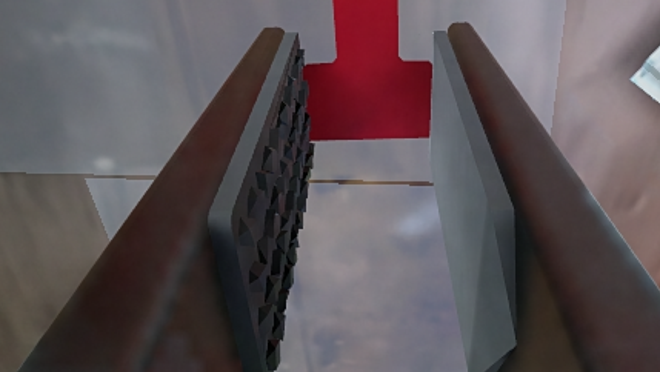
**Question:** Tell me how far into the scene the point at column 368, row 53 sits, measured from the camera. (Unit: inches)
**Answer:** Approximately 3.3 inches.

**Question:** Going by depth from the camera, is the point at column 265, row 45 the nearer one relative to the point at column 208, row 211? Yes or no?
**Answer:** no

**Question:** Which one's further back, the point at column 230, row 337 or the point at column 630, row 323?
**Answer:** That's the point at column 230, row 337.

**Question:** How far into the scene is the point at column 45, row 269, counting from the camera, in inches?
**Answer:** It's roughly 6.5 inches from the lens.

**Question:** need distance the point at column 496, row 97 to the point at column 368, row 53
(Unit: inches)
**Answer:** I get 1.2 inches.

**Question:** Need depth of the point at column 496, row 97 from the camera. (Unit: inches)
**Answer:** Roughly 2.3 inches.

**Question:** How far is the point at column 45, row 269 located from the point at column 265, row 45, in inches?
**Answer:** ~4.8 inches

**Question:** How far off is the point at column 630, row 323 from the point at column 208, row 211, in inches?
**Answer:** Around 1.3 inches, point to point.

